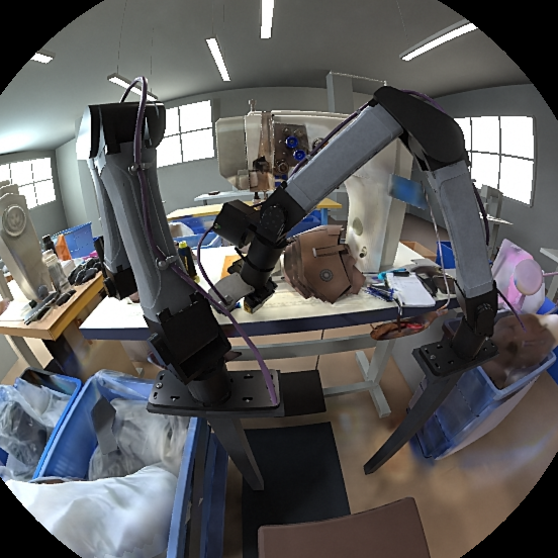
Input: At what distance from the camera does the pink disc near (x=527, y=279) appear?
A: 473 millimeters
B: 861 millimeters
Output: A
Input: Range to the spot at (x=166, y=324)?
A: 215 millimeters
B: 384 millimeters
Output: A
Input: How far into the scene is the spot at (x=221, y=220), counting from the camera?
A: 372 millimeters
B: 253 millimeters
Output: A
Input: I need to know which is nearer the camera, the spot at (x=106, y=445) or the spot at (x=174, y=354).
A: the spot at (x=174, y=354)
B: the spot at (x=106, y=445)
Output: A
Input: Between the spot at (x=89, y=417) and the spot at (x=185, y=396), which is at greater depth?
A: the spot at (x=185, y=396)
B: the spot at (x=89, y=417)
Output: B
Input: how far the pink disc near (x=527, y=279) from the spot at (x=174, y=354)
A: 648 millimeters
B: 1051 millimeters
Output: B
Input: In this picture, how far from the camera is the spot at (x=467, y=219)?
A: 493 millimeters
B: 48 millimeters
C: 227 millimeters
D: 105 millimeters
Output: C
